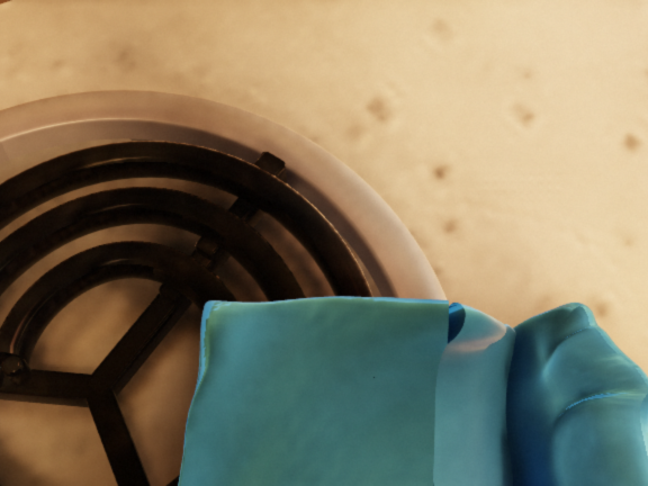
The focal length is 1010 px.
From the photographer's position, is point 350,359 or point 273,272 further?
point 273,272

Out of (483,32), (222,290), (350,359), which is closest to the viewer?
(350,359)

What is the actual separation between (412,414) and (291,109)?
0.094 meters

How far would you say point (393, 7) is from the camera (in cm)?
23.4

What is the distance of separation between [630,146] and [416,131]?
0.046 meters

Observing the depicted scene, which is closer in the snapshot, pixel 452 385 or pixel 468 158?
pixel 452 385

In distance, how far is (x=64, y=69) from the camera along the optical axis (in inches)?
8.84

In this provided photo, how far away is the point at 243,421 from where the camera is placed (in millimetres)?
142

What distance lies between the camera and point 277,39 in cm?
22.9

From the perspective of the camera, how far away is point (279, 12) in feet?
0.763

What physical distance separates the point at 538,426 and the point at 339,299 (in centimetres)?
3.8

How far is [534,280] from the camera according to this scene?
203 mm

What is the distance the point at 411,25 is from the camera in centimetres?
23.2

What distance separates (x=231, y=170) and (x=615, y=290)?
0.264ft

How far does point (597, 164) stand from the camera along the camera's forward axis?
215 millimetres

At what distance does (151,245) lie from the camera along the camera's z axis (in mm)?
184

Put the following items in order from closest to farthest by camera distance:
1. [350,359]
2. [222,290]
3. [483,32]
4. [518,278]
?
[350,359] → [222,290] → [518,278] → [483,32]

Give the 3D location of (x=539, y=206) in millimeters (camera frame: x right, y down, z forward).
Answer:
(45, -8, 211)

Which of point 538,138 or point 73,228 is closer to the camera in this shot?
point 73,228

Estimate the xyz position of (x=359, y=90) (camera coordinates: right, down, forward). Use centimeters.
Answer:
(0.8, -3.4, 22.3)

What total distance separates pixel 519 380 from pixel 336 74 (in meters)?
0.092

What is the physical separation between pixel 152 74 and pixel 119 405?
7.9 centimetres

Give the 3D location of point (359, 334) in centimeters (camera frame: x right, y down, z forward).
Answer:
(0.5, 1.3, 14.7)
